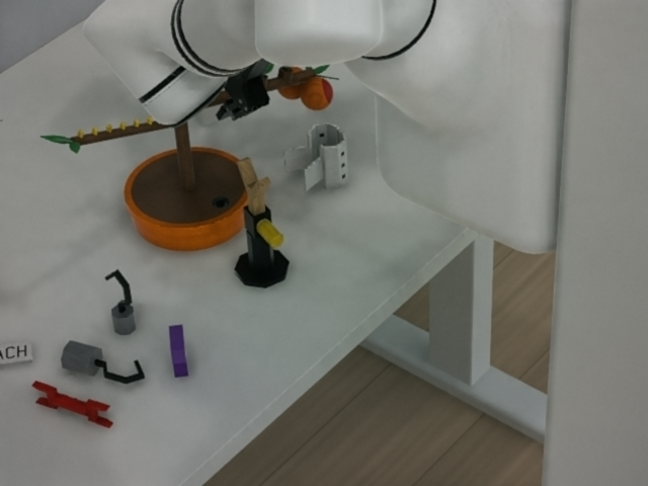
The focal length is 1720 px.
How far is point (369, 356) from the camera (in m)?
2.665
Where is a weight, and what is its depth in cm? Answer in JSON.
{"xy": [124, 311], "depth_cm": 164.7}
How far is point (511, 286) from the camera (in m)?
2.772
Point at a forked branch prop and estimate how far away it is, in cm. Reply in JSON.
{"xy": [255, 186], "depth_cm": 162.8}
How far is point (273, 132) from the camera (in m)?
1.888
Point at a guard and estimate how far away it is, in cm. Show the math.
Pixel: (324, 149)
Edge pixels: (284, 158), (347, 155)
Size in pixels = √((347 - 284)² + (158 - 155)²) = 63 px
Physical size ≈ 6.6 cm
Depth = focal length · physical size / size in pixels = 1720 · 6.6 / 63 = 180.2 cm
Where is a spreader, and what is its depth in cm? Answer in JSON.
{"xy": [86, 408], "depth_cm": 156.0}
